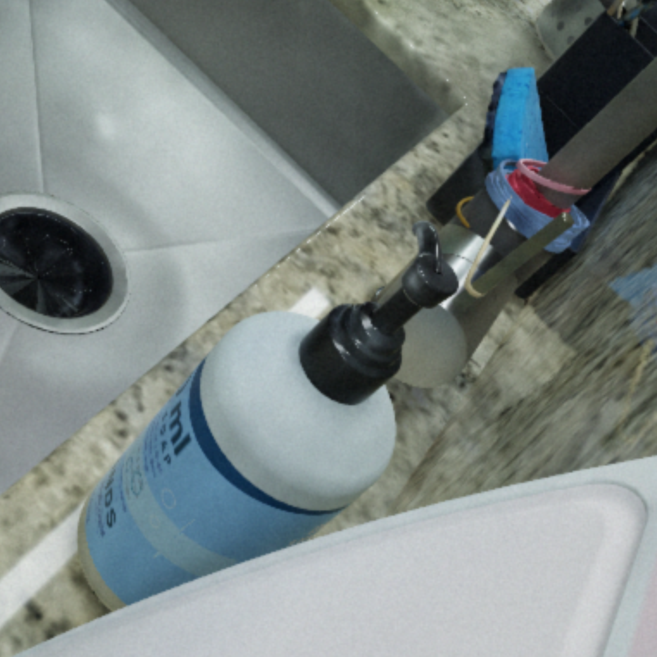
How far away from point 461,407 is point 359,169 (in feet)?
1.13

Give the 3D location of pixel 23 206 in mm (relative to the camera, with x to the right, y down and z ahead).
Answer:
(-202, -81, 702)

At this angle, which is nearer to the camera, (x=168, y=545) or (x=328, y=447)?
(x=328, y=447)

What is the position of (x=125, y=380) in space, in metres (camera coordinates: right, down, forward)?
(-0.125, 0.032, 0.659)

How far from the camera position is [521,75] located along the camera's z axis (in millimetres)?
655

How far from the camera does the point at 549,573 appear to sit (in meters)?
0.17

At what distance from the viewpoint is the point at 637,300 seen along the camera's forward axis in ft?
1.36

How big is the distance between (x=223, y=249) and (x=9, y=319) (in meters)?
0.19

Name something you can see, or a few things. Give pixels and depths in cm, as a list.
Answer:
- gooseneck tap [571, 168]: 49.5 cm

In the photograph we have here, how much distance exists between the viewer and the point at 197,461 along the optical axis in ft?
1.08

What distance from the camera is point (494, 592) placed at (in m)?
0.18

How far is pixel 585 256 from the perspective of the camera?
24.61 inches

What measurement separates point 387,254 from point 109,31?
0.38 metres

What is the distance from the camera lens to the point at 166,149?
0.81 metres

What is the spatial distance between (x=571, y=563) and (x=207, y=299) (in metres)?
0.59

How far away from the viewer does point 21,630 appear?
1.198ft

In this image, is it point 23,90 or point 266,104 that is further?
point 266,104

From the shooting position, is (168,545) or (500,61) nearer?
(168,545)
